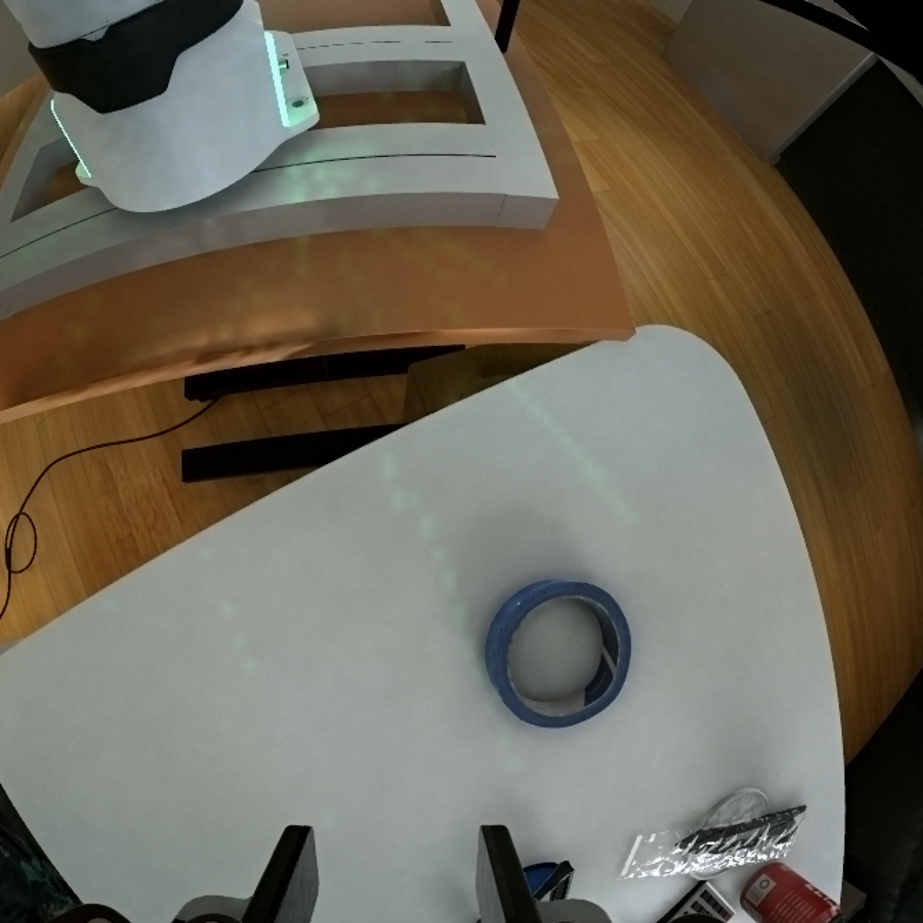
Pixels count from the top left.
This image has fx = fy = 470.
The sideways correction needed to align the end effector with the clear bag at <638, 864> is 19 cm right.
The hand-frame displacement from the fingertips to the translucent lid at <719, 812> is 28 cm right, 16 cm down and 22 cm forward.
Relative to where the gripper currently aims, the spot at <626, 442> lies 16 cm right and 15 cm up.
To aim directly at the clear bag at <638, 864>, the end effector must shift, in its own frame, down.
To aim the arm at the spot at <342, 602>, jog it 4 cm left and 4 cm up.
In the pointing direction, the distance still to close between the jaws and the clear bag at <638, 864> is 20 cm.
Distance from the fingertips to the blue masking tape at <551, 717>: 20 cm.
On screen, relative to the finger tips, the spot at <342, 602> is higher.
